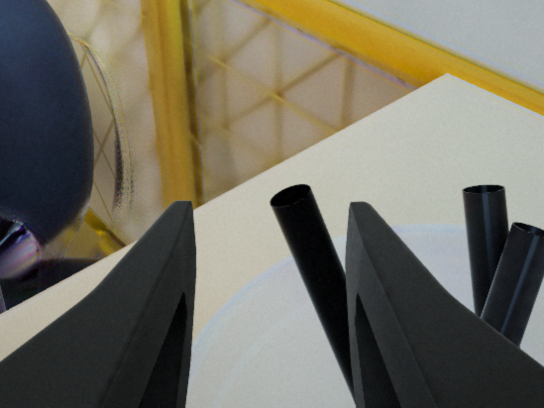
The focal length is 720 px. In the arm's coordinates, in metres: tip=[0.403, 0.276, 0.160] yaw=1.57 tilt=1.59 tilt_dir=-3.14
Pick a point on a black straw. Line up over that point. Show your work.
Black straw: at (503, 303)
Going straight down, the gripper lands: below the picture
Offset right in the picture ≈ 0.058 m
Offset up in the picture ≈ 0.037 m
Picture right, in the arm's axes = (cos(yaw), sin(yaw)) = (cos(1.57), sin(1.57)) = (0.001, 1.000)
Picture up, in the arm's axes = (-sin(yaw), cos(yaw)) = (-1.000, 0.001)
Move = offset right × picture right + offset up × picture up = 0.058 × (0.001, 1.000) + 0.037 × (-1.000, 0.001) = (-0.037, 0.058) m
Target = tip + move = (0.403, 0.276) + (-0.037, 0.058) = (0.366, 0.334) m
Length of the move = √((-0.037)² + 0.058²) = 0.069 m
Lined up before moving (within 0.02 m)? 0.069 ≥ 0.02, so no
